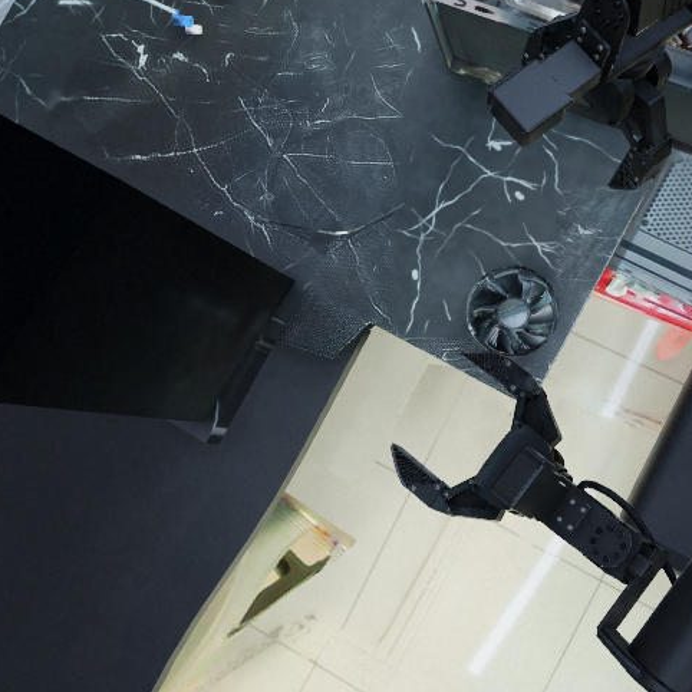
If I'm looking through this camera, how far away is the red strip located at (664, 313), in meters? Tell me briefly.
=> About 1.37 m from the camera.
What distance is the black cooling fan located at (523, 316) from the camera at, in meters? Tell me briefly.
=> Its depth is about 1.01 m.
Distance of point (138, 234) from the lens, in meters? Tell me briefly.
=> It's roughly 0.80 m from the lens.
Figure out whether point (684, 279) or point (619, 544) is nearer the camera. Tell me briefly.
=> It's point (619, 544).
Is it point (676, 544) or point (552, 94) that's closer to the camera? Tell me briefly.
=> Closer: point (552, 94)
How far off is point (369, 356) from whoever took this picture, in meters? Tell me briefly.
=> The depth is 1.50 m.
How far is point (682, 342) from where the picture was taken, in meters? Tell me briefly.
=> Its depth is about 1.59 m.
